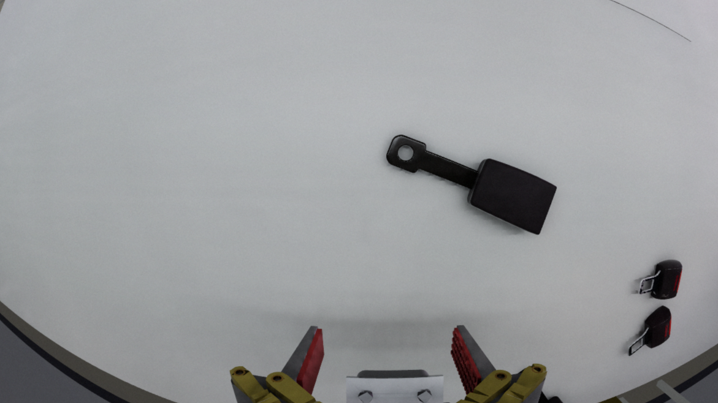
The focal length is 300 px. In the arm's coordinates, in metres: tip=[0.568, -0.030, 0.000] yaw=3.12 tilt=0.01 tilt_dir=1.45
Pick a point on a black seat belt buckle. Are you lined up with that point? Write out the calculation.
Black seat belt buckle: at (500, 180)
Where the gripper would land: (385, 285)
Offset right in the picture ≈ 0.099 m
Offset up in the picture ≈ 0.104 m
Picture right, in the arm's axes = (cos(yaw), sin(yaw)) = (cos(3.12), sin(3.12)) = (-1.000, 0.022)
Picture up, in the arm's axes = (-sin(yaw), cos(yaw)) = (-0.022, -1.000)
Move = offset right × picture right + offset up × picture up = 0.099 × (-1.000, 0.022) + 0.104 × (-0.022, -1.000) = (-0.101, -0.102) m
New position = tip + move = (0.568, -0.030) + (-0.101, -0.102) = (0.467, -0.132) m
Length of the move = √((-0.101)² + (-0.102)²) = 0.144 m
Lined up (within 0.02 m)? 0.144 ≥ 0.02, so no
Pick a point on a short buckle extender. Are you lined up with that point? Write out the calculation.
Short buckle extender: at (672, 272)
Where the gripper would land: (385, 285)
Offset right in the picture ≈ 0.382 m
Offset up in the picture ≈ -0.010 m, ignoring height (the point only appears above the landing spot because of the viewpoint)
Picture right, in the arm's axes = (cos(yaw), sin(yaw)) = (cos(3.12), sin(3.12)) = (-1.000, 0.022)
Picture up, in the arm's axes = (-sin(yaw), cos(yaw)) = (-0.022, -1.000)
Move = offset right × picture right + offset up × picture up = 0.382 × (-1.000, 0.022) + (-0.010) × (-0.022, -1.000) = (-0.382, 0.018) m
New position = tip + move = (0.568, -0.030) + (-0.382, 0.018) = (0.186, -0.012) m
Length of the move = √((-0.382)² + 0.018²) = 0.382 m
Lined up (within 0.02 m)? 0.382 ≥ 0.02, so no
